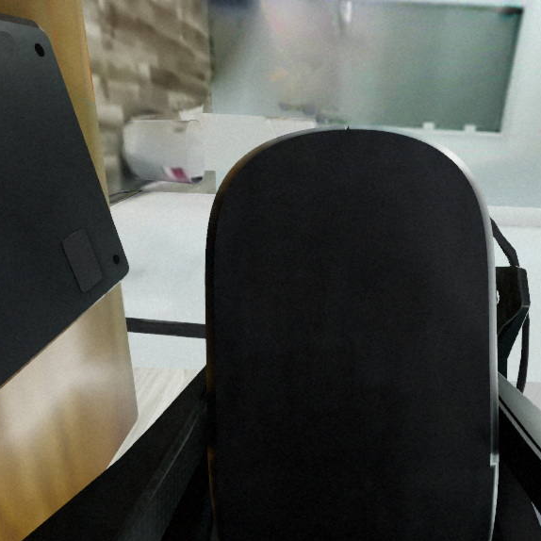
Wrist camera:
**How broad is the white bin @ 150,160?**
27.4cm

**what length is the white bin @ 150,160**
39.4cm

